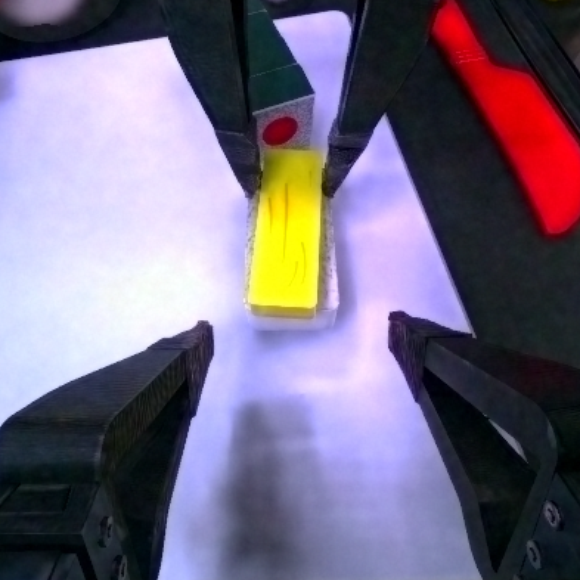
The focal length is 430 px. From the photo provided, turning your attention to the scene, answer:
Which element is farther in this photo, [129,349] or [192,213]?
[192,213]

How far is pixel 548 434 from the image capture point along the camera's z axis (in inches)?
2.98

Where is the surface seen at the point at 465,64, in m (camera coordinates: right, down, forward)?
(0.106, -0.137, 0.269)

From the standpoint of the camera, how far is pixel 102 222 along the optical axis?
8.53 inches

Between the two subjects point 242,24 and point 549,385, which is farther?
point 242,24

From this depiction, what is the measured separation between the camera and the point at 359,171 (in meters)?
0.23

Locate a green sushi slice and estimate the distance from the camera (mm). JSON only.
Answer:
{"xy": [261, 61], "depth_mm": 213}

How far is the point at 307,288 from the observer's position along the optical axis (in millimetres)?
158

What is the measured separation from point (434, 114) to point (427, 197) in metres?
0.06

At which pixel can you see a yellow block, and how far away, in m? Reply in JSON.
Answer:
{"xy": [279, 194], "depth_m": 0.177}

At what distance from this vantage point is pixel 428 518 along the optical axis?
157 millimetres

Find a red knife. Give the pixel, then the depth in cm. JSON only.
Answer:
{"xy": [560, 183], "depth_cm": 23.0}

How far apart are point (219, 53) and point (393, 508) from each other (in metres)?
0.17

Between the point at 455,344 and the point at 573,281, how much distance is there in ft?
0.43

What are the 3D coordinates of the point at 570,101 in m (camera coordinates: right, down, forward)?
(0.164, -0.111, 0.263)

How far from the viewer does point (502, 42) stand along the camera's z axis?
28.6 centimetres

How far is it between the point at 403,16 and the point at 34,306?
0.615 feet

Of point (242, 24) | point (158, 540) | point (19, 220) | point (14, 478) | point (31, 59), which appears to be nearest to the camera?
point (14, 478)

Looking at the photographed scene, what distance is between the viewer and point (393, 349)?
0.484ft

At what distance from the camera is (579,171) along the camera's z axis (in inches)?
9.20
